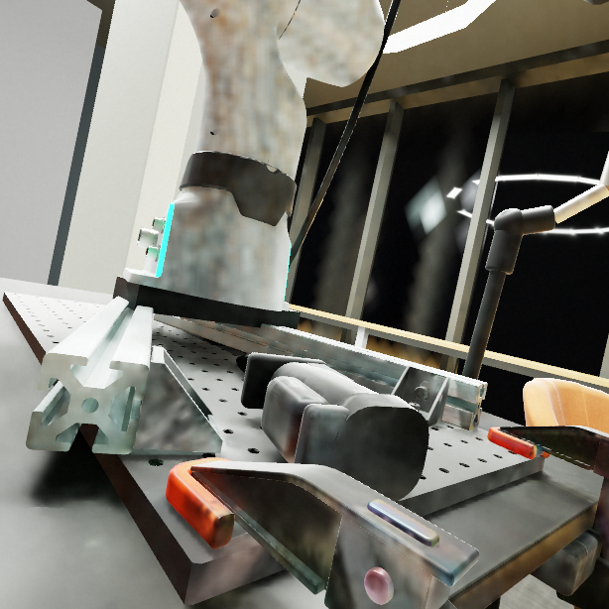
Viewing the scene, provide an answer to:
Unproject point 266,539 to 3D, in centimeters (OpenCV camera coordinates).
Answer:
(-1.1, 6.9, 11.8)

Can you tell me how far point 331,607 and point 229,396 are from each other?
8.02 inches

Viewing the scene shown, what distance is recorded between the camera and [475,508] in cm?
22.3

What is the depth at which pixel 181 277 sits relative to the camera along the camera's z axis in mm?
378

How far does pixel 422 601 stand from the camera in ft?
0.278

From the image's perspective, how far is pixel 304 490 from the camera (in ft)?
0.374

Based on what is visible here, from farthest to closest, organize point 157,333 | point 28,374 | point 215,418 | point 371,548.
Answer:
1. point 157,333
2. point 28,374
3. point 215,418
4. point 371,548

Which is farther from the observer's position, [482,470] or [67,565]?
[482,470]

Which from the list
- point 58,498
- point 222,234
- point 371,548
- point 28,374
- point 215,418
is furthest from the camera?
point 222,234

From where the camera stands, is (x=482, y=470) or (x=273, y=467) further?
(x=482, y=470)

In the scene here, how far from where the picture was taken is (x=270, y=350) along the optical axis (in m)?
0.469

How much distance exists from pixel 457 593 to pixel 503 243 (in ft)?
1.498

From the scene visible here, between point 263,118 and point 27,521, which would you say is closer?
point 27,521

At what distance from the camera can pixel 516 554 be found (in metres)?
0.183

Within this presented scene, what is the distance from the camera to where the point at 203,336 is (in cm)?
53.6

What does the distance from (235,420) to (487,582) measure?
149mm

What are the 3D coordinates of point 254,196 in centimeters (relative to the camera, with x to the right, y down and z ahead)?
(-4.8, -10.4, 38.8)

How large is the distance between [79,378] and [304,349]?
0.952ft

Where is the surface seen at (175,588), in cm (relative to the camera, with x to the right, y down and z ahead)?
(-3.9, 8.6, 12.2)

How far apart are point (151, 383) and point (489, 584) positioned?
166 mm

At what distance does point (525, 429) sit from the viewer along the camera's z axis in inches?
12.29

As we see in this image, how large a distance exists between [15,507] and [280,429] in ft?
0.333

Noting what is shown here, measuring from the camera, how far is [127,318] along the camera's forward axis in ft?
1.231
